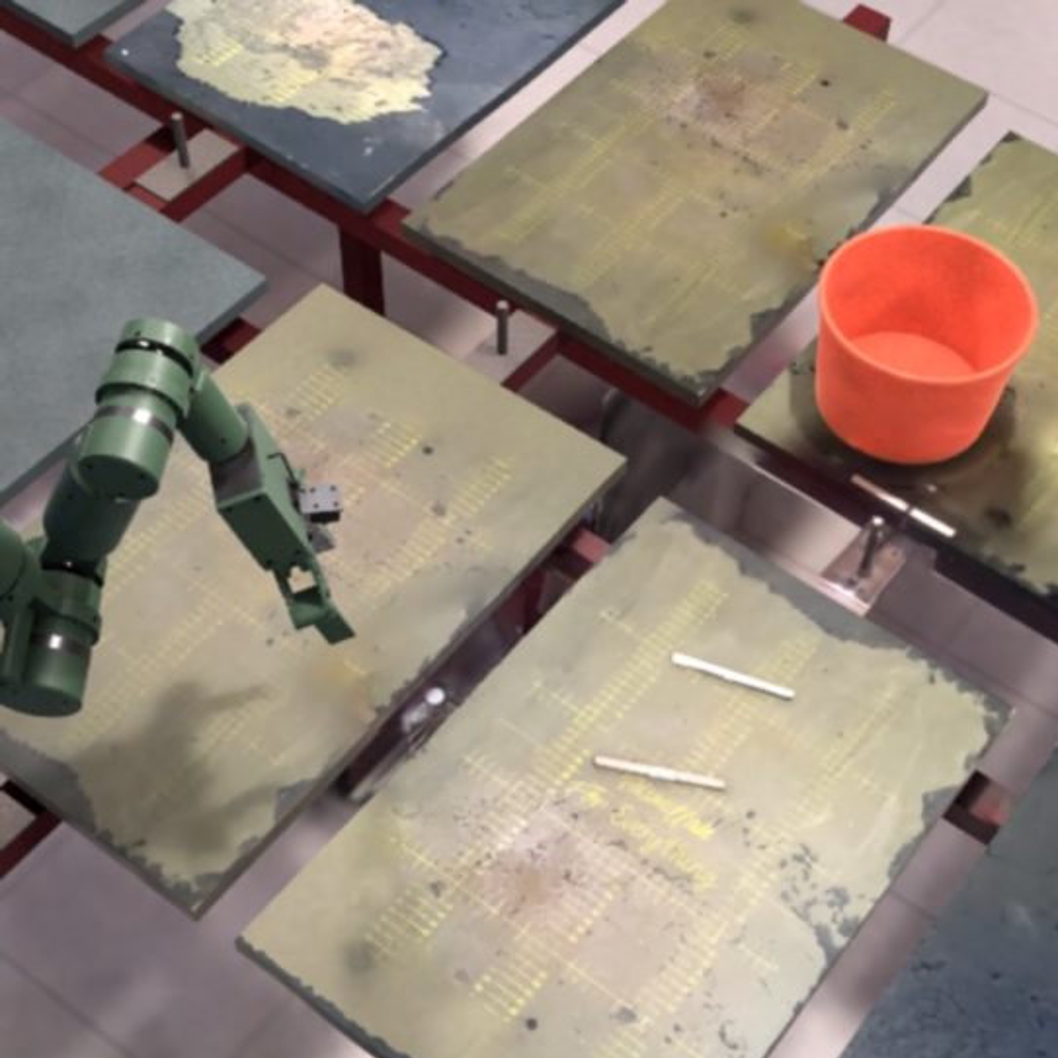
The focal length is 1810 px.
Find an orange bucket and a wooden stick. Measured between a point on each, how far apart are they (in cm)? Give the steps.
Orange bucket: at (889, 379), depth ≈ 178.9 cm
Wooden stick: at (649, 772), depth ≈ 166.7 cm
Offset in the image plane ≈ 44.6 cm
Depth offset = 178.9 − 166.7 = 12.2 cm
Straight-line distance = √(offset in the image plane² + depth offset²) = √(44.6² + 12.2²) = 46.2 cm
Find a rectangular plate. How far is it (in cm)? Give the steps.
Pixel: (877, 549)
Edge pixels: (846, 546), (891, 583)
Size in pixels = √((891 − 846)² + (583 − 546)²) = 58 px
Physical size ≈ 6.1 cm
Distance from the camera = focal length × physical size ÷ size in pixels = 1810 × 6.1 ÷ 58 = 190.4 cm
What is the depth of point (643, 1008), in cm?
153.8
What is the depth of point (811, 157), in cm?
217.2
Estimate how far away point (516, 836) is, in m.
1.624
